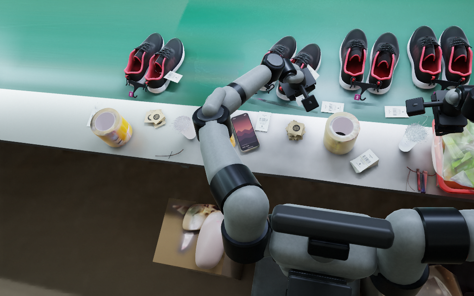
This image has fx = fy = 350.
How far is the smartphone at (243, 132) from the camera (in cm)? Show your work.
Physical span ≈ 7.0 cm
Opposite edges: (236, 135), (254, 129)
Apparent span = √((254 − 236)² + (135 − 129)²) = 19 px
Distance from the camera = focal length × physical span / apparent span = 350 × 7.0 / 19 = 128.9 cm
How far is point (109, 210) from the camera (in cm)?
206.1
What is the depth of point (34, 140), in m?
1.441
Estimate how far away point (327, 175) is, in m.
1.200
